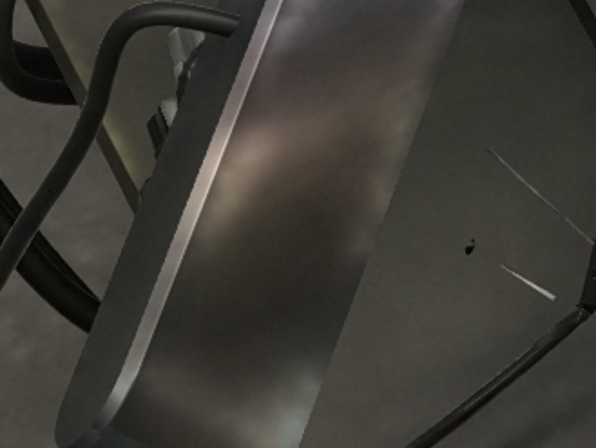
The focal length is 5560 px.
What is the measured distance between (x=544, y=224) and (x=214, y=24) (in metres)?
0.553

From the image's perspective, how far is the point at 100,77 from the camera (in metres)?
1.035

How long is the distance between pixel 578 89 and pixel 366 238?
58.3 centimetres

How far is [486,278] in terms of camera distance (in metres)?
1.558

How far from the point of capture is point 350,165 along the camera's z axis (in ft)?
3.316

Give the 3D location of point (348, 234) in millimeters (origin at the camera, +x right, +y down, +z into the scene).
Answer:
(9, 2, 1007)

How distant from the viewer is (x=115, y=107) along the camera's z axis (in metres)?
1.569

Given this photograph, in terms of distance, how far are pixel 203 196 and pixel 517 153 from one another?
0.584 meters

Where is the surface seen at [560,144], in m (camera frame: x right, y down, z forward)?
(0.074, -0.023, 1.578)

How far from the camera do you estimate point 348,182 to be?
1.010 meters

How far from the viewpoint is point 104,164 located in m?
2.577

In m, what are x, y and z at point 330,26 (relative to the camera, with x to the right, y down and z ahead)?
(0.006, -0.036, 1.017)

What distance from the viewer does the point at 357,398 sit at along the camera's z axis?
5.047 feet

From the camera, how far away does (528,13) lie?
1.594 metres

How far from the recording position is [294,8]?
3.328 ft

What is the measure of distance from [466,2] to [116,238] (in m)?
0.979
